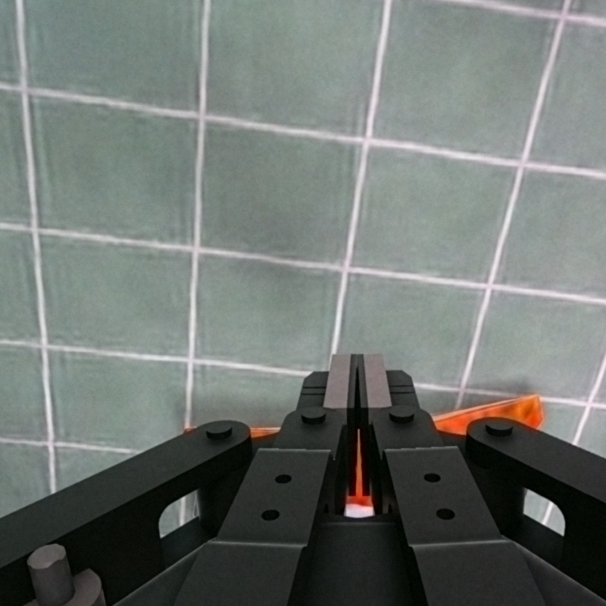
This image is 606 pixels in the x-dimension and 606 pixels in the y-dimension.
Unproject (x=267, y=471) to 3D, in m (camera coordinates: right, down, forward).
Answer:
(-0.005, 0.026, 0.089)

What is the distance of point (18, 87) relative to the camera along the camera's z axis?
169 mm

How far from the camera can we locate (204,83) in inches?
6.63

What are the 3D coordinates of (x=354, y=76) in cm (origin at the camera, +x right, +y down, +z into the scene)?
(1.4, -6.2, 16.7)

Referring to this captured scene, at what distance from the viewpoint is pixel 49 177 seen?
17.7cm

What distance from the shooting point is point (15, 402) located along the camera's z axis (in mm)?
203

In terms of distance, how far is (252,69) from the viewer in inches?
6.58

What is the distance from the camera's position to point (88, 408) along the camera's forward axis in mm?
204

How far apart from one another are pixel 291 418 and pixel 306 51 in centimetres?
10.3

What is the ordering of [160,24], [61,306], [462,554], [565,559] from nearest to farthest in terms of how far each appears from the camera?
[462,554] → [565,559] → [160,24] → [61,306]

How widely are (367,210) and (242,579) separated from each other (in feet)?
0.440

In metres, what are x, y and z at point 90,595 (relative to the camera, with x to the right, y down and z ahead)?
(-0.030, 0.042, 0.082)

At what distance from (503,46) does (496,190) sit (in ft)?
0.127

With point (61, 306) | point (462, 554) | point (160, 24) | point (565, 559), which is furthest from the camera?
point (61, 306)

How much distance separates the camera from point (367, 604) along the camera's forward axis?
2.69 inches

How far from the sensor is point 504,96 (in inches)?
6.65

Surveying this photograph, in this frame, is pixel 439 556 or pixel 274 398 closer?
pixel 439 556

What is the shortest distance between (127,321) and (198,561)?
5.37 inches

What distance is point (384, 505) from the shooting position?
0.313ft

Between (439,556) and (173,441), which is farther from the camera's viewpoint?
(173,441)

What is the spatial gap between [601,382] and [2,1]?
21.4 centimetres

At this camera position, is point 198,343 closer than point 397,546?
No

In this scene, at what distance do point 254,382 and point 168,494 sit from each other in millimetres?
104
